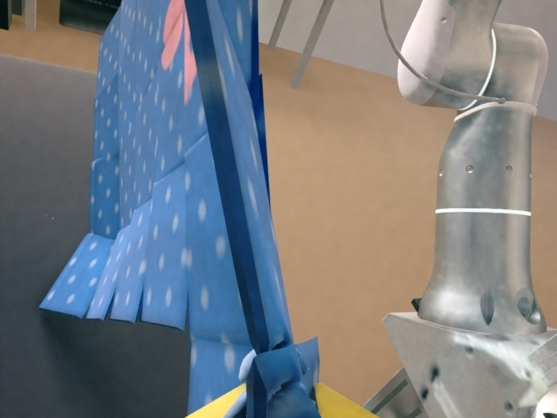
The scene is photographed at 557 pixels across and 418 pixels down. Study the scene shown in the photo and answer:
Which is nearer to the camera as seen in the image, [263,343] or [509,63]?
[263,343]

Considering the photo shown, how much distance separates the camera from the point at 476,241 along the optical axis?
56.1 cm

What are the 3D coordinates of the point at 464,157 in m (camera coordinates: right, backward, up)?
(0.251, -0.580, 0.069)

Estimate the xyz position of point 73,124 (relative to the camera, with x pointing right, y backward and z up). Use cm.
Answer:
(-29.5, -61.8, 12.1)

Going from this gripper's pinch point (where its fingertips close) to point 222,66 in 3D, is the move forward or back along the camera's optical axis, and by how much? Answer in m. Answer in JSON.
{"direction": "back", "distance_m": 0.020}

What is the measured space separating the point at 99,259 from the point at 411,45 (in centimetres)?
49.1

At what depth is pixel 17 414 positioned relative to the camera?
332 mm

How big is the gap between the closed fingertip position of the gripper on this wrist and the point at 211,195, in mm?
92

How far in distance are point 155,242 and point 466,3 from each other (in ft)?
1.654

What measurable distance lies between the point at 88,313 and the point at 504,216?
49.7 centimetres

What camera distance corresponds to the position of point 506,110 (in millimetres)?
572

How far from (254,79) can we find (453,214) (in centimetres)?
50.8

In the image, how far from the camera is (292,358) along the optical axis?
0.082 m

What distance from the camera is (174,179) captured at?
0.225m

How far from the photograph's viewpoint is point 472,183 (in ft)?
1.869

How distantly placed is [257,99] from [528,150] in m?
0.554

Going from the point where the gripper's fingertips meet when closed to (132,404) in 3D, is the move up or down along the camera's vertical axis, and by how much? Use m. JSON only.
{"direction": "down", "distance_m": 0.113}

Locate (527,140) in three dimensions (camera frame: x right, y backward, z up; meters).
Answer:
(0.334, -0.576, 0.092)

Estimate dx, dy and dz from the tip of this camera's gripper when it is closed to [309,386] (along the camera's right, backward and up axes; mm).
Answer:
(6, 6, 12)

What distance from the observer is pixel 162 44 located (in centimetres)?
26.9

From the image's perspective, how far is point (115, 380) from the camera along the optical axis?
0.377m

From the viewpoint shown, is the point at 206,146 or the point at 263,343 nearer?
the point at 263,343

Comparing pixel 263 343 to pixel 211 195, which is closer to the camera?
pixel 263 343

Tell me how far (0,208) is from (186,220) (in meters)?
0.375

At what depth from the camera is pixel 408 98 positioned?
2.046ft

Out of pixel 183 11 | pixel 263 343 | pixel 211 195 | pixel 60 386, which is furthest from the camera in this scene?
pixel 60 386

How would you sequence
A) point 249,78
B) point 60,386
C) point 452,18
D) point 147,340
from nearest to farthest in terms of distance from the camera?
point 249,78, point 60,386, point 147,340, point 452,18
